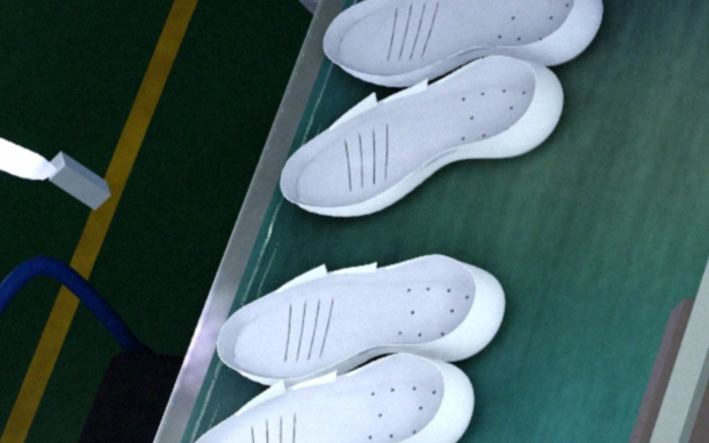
The 3D distance between the surface at (224, 269) and the surface at (616, 132) comes to 0.37 m.
The distance from the surface at (361, 182) to the white shoe sole at (326, 325) is 0.13 m.
In this image, the depth of the white shoe sole at (326, 325) is roughly 2.61 m.
From the lens, the surface at (616, 132) is about 2.56 m away.
In this image, the depth of the surface at (224, 269) is roughly 2.71 m.
